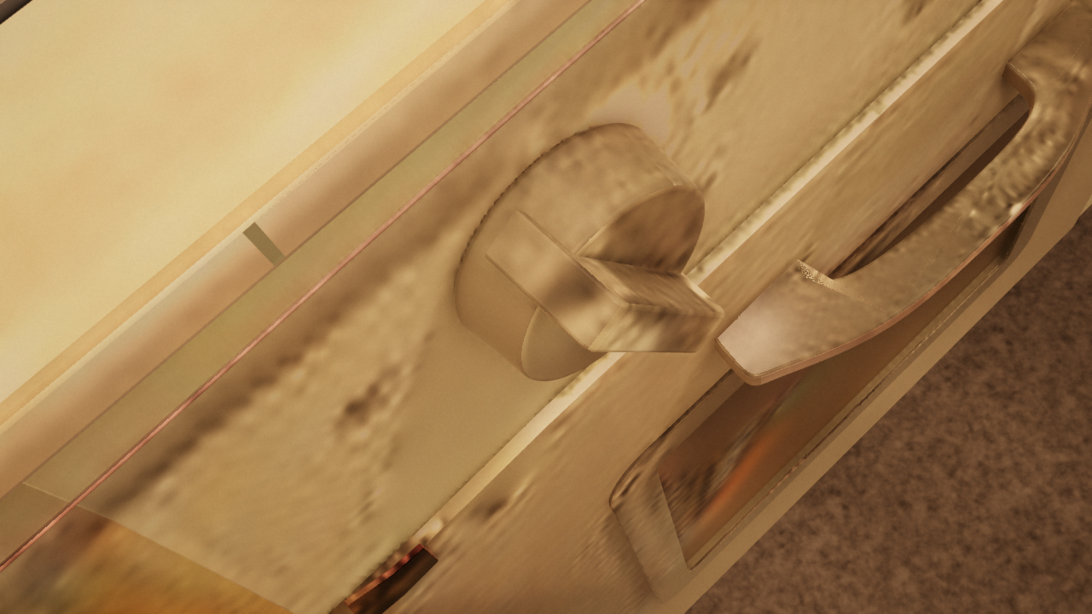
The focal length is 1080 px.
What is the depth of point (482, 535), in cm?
22.4
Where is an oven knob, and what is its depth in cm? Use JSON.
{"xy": [597, 248], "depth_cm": 14.4}
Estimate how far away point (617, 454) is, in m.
0.25
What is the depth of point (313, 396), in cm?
14.8
